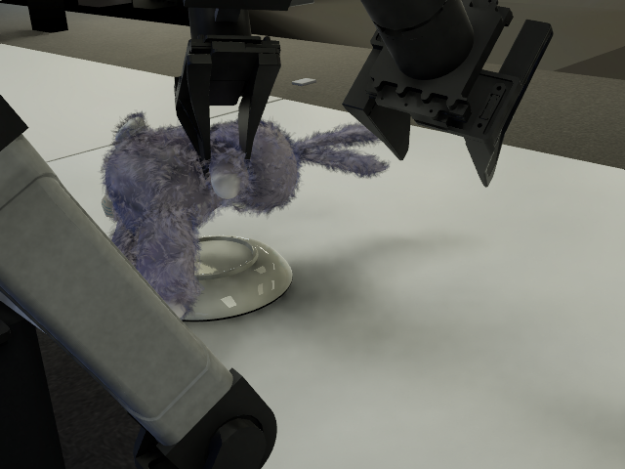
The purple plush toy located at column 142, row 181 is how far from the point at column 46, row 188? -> roughly 36.7 cm
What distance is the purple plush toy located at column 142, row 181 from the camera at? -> roughly 72.1 cm
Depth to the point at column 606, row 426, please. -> roughly 60.4 cm
